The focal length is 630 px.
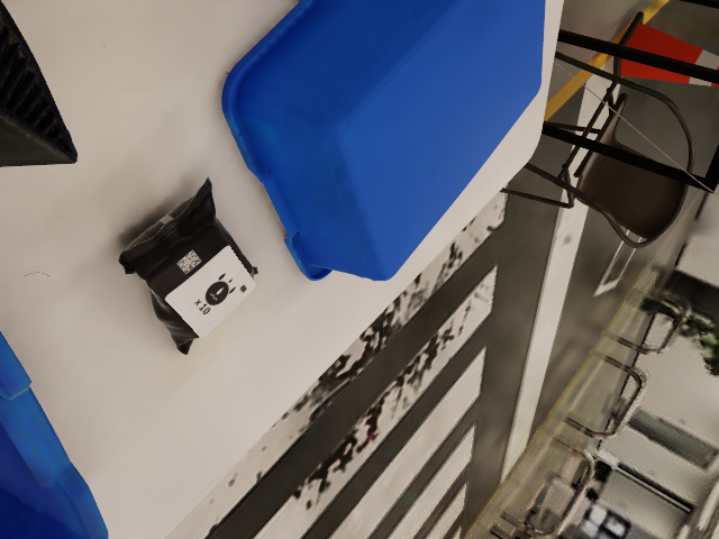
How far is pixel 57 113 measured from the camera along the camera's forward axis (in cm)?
15.6

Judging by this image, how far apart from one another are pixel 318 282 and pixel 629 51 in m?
1.474

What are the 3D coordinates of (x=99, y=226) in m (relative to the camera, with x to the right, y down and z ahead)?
(-0.155, -0.026, 0.378)

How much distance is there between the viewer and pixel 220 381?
54.7 cm

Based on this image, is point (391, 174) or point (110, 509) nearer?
point (391, 174)

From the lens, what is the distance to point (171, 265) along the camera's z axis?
1.271 feet

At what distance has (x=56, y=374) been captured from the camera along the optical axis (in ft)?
1.314

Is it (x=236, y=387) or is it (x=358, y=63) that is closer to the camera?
(x=358, y=63)

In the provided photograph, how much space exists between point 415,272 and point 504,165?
21.3cm

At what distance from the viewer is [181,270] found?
0.395 meters

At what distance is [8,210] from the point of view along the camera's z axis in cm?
32.9

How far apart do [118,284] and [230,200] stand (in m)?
0.100

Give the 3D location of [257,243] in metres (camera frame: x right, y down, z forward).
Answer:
(-0.081, -0.021, 0.506)

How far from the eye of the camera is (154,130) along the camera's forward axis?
1.248ft

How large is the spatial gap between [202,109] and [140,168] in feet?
0.182

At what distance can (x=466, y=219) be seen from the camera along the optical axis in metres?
0.836
